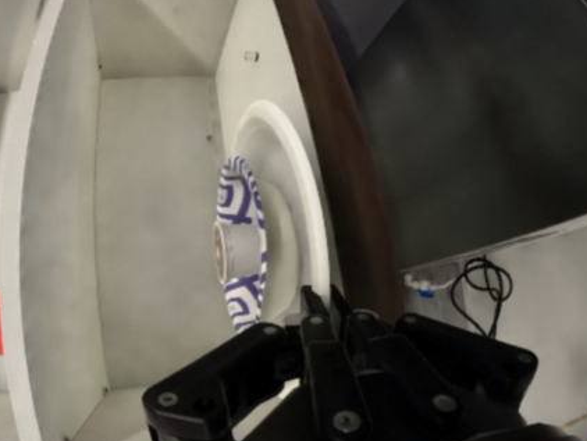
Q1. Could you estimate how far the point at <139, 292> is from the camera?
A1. 460 millimeters.

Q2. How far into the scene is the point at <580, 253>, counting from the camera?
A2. 533 millimeters.

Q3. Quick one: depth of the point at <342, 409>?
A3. 67 millimeters.

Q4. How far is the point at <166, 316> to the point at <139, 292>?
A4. 56 millimeters.

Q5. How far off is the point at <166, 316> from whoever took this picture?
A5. 466 millimeters.

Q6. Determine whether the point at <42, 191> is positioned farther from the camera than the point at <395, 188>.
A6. No.

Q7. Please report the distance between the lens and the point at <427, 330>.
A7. 111 millimeters.

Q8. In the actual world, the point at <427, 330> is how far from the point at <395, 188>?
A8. 406 millimeters.

